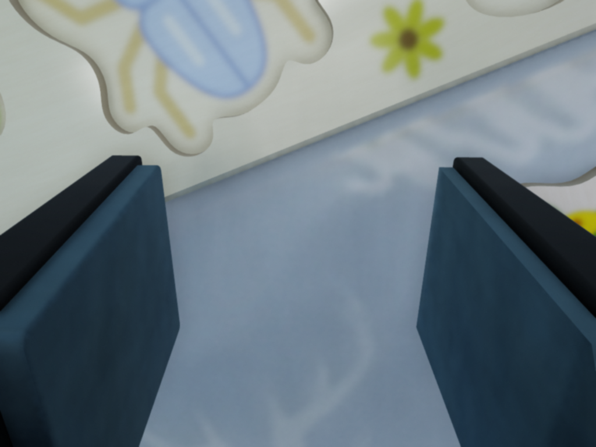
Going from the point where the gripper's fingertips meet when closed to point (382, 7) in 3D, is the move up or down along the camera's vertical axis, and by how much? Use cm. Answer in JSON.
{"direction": "up", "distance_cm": 4.3}

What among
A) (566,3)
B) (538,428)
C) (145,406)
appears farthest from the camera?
(566,3)

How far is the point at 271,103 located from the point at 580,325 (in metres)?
0.07

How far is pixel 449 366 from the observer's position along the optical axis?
2.45 inches

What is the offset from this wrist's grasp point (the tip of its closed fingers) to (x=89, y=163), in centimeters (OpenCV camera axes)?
(-4.0, -1.6, 1.9)

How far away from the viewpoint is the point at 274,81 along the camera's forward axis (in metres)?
0.09

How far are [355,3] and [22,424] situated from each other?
3.11 inches

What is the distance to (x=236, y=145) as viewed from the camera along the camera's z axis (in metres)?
0.09

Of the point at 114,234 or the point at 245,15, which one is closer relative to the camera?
the point at 114,234

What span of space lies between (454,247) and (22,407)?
4.9cm

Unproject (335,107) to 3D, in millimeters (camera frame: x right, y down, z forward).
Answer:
(7, -22, 89)

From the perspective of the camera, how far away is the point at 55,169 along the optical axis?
0.09 meters

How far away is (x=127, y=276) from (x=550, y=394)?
0.04m

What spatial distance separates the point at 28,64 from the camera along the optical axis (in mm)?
87

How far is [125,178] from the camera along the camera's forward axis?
6.1 centimetres

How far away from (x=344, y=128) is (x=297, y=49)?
1.7 cm

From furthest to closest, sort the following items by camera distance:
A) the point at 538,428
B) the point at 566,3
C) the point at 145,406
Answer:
the point at 566,3 → the point at 145,406 → the point at 538,428

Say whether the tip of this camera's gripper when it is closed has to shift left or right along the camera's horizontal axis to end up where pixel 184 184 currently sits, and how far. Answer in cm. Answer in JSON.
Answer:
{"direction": "left", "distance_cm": 2.2}

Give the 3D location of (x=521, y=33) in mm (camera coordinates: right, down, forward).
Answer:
(40, -34, 86)

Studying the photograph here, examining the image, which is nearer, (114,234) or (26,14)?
(114,234)

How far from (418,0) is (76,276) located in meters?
0.07

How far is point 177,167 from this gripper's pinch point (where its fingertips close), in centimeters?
3.4

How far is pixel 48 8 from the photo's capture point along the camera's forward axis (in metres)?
0.09

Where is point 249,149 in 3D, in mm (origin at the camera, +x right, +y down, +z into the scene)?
(-9, -14, 91)

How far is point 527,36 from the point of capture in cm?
8.6

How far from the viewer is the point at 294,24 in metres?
0.09

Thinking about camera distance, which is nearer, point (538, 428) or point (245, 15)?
point (538, 428)
